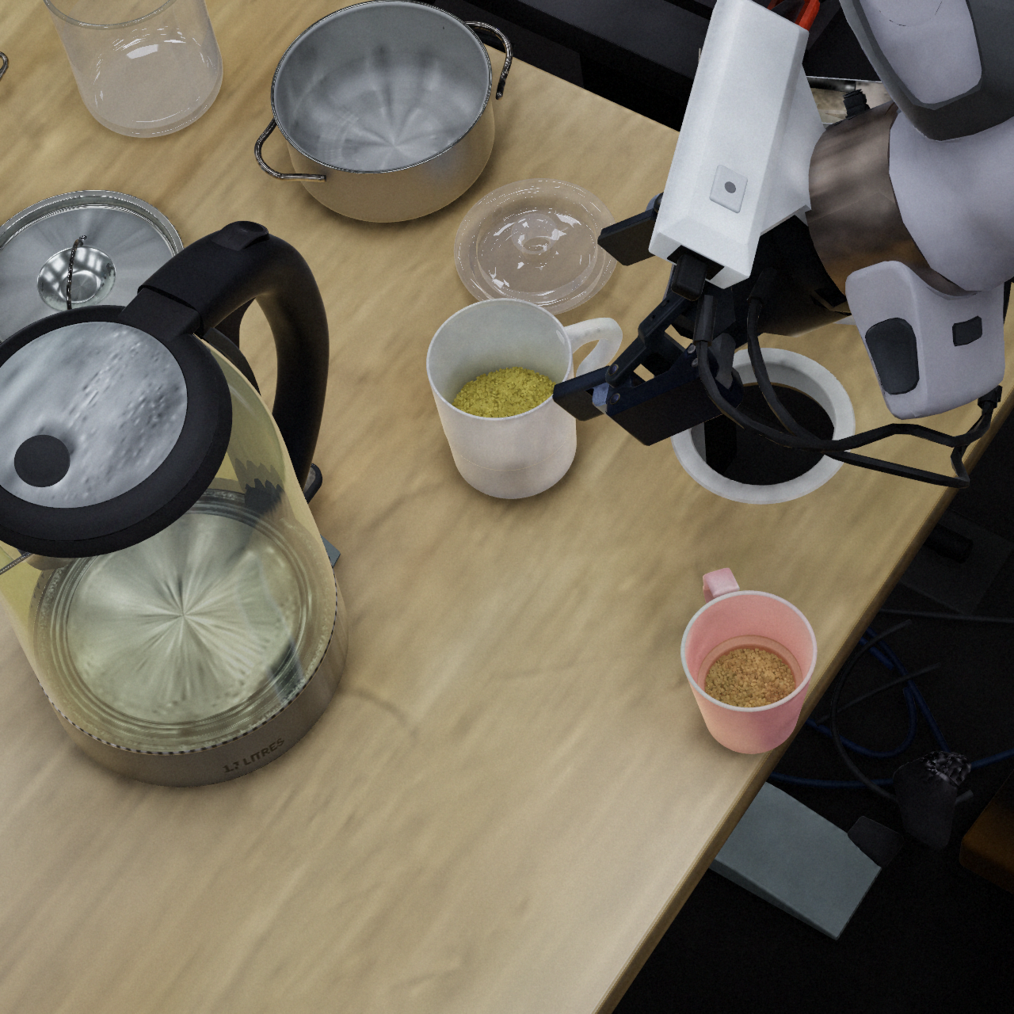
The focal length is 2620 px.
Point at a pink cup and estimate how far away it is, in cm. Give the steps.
Position in the image: (730, 627)
Edge pixels: (718, 742), (768, 593)
Apparent size = √((768 − 718)² + (742 − 593)²) = 157 px
True size ≈ 7.8 cm
Depth = focal length × true size / apparent size = 2620 × 7.8 / 157 = 130.2 cm
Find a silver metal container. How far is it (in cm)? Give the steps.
Position in the image: (417, 123)
Edge pixels: (272, 79), (494, 138)
Apparent size = √((494 − 272)² + (138 − 79)²) = 230 px
True size ≈ 12.5 cm
Depth = focal length × true size / apparent size = 2620 × 12.5 / 230 = 142.4 cm
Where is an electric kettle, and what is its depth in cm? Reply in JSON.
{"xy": [135, 596], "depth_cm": 112.2}
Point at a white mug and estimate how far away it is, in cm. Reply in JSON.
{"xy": [482, 347], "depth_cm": 132.9}
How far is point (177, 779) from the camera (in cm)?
126.2
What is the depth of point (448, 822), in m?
1.25
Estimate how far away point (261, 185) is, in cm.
145.9
